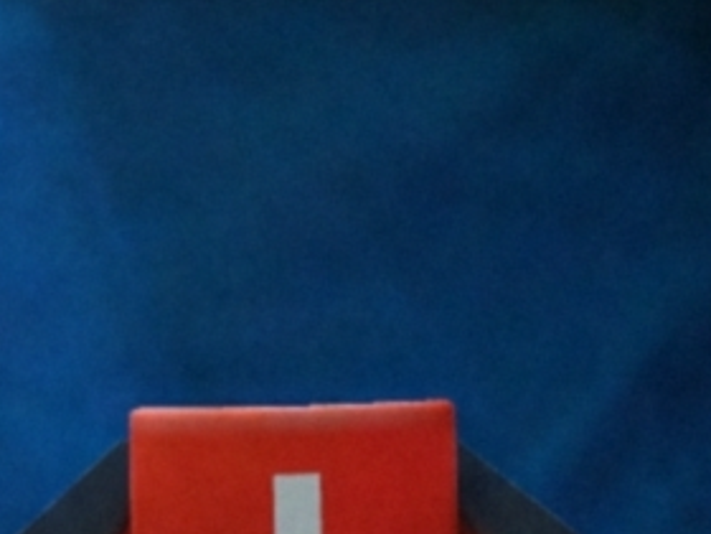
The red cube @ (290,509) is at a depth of 7 centimetres.
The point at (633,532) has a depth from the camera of 14 centimetres.
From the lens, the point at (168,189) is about 14 centimetres away.
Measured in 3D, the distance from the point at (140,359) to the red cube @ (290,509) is 8 centimetres.
